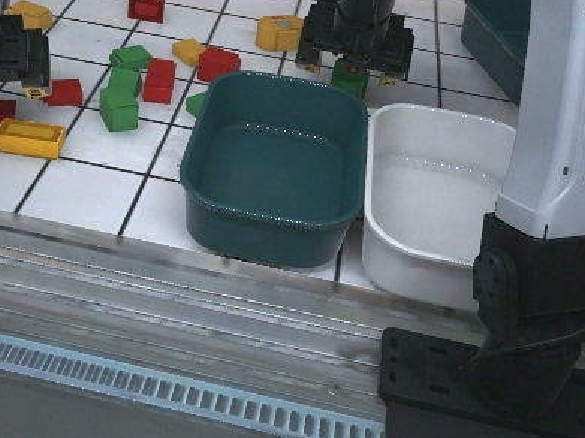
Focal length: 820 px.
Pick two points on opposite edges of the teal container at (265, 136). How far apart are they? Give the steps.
Actual size ≈ 16.5 cm
Edge pixels: (184, 152), (364, 185)
Apparent size = √((364 − 184)² + (185 − 152)²) = 183 px
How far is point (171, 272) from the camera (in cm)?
74.6
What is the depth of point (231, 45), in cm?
106.8
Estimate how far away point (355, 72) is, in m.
0.98
